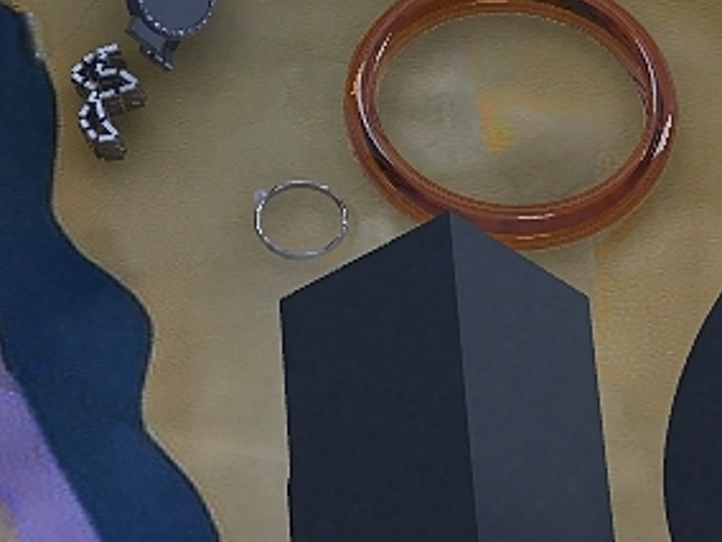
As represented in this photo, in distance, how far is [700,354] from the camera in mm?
467

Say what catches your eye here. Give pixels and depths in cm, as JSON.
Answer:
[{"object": "reddish-brown bangle", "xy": [550, 220], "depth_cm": 97.9}]

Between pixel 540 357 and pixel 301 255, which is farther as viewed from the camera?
pixel 301 255

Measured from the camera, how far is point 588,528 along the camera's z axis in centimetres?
48.9

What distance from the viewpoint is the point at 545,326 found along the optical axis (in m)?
0.50

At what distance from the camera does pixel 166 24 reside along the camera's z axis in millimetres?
1005

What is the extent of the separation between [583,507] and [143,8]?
1.718ft

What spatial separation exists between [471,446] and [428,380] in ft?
0.04

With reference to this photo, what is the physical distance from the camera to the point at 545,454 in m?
0.49

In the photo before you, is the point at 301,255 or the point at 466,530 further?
the point at 301,255

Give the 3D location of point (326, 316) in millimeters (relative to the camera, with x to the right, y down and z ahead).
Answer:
(-4, 5, 500)

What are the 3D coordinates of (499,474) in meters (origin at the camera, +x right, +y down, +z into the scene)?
(0.015, 0.022, 0.479)

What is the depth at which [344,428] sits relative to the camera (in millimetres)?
491

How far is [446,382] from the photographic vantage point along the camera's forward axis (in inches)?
19.02

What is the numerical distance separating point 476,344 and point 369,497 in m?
0.02

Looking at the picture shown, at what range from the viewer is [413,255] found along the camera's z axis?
495 millimetres
